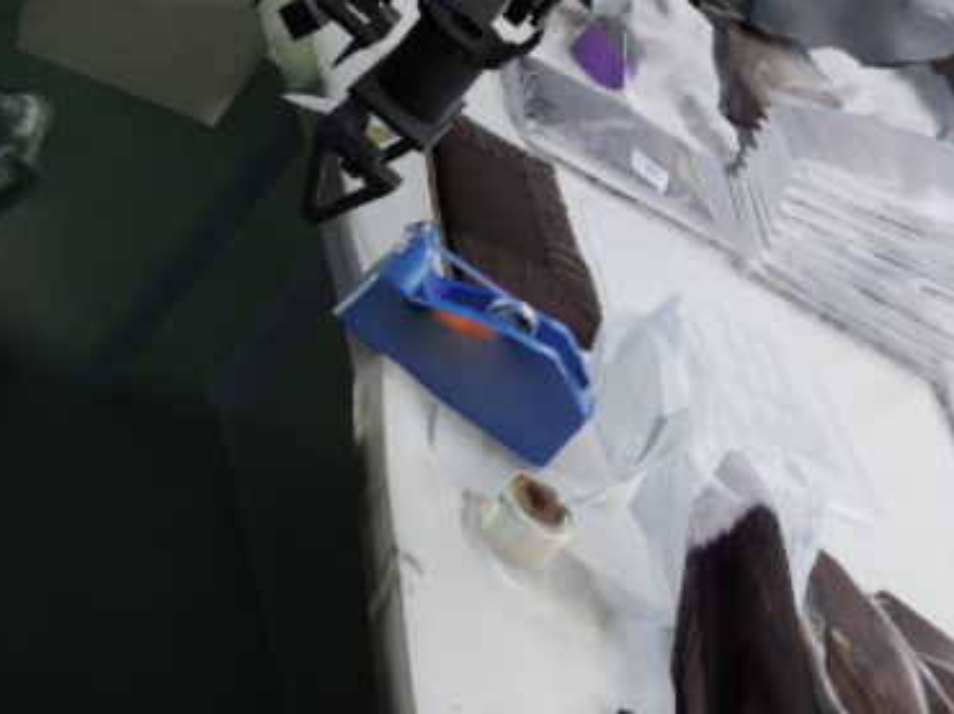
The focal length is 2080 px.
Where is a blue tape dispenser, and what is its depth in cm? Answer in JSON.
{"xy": [452, 349], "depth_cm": 173.5}
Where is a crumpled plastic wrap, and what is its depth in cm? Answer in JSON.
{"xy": [663, 76], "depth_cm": 246.9}
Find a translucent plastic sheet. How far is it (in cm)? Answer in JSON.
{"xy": [645, 416], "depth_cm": 172.4}
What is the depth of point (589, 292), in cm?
198.1
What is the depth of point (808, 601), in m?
1.758
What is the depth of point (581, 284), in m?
1.980
